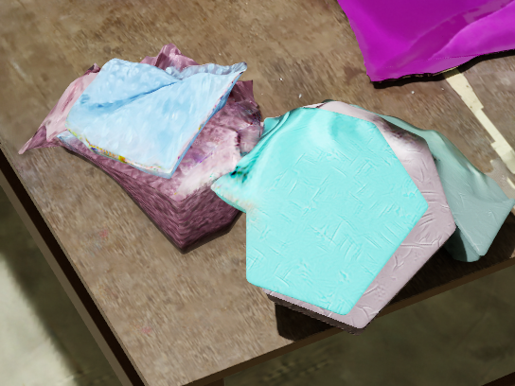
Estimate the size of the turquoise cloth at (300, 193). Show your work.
Physical span ≈ 22.8 cm
Endpoints: (247, 153), (388, 261)
Span in the image = √((388 - 247)² + (261 - 153)²) = 178 px
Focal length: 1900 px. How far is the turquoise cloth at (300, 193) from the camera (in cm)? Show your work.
Distance from the camera = focal length · physical span / span in the image = 1900 · 22.8 / 178 = 243.4 cm
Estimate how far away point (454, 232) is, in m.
2.393
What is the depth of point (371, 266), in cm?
226.0
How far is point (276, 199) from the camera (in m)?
2.294
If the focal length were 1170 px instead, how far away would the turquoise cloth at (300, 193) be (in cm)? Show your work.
Distance from the camera = focal length · physical span / span in the image = 1170 · 22.8 / 178 = 149.9 cm
